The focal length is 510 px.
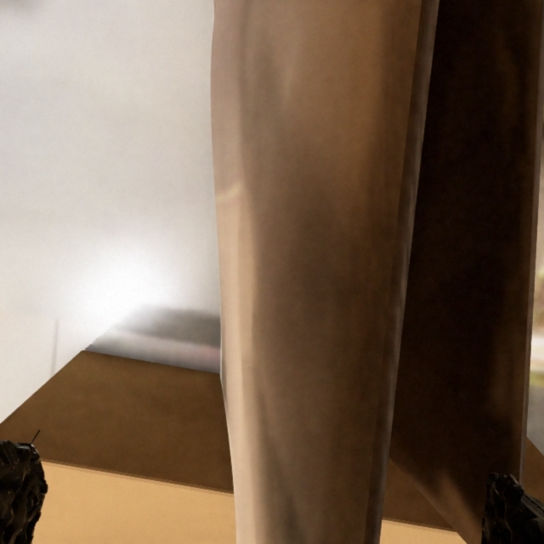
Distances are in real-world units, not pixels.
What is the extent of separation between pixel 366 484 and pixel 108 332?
0.354 meters

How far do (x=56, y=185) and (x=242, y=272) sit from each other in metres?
0.256

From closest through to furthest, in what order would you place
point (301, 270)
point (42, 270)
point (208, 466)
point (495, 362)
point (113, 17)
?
point (301, 270)
point (495, 362)
point (208, 466)
point (113, 17)
point (42, 270)

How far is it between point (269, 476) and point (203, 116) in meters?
0.294

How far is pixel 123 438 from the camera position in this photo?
27.4 cm

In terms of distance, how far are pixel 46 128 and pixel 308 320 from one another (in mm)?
340

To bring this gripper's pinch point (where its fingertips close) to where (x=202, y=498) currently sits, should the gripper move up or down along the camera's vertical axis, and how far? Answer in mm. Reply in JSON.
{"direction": "down", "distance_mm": 69}

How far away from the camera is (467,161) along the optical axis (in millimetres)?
96

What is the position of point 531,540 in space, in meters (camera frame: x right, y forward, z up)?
(0.040, 0.078, -0.041)

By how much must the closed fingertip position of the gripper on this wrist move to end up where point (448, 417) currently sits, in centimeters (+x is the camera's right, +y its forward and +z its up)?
(4.4, 2.3, 0.6)

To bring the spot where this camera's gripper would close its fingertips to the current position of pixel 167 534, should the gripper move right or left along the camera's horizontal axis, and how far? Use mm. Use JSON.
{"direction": "left", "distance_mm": 49}

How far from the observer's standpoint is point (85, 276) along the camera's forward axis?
366 mm

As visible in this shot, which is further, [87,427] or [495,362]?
[87,427]

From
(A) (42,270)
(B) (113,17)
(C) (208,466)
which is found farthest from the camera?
(A) (42,270)

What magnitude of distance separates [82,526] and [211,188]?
21.5cm

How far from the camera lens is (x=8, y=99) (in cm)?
34.2

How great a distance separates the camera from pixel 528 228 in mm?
85

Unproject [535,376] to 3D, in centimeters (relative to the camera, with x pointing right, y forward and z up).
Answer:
(19.3, 37.2, -7.7)

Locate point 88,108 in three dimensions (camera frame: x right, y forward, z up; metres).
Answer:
(-0.124, 0.342, 0.110)

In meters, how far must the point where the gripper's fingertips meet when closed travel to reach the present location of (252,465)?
0.020

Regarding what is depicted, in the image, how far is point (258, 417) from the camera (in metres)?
0.103

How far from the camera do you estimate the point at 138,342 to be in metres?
0.375

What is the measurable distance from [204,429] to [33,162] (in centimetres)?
21.6

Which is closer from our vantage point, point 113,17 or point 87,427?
point 87,427

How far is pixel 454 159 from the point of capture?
3.94 inches

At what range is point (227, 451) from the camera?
0.913 feet

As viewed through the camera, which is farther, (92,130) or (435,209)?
(92,130)
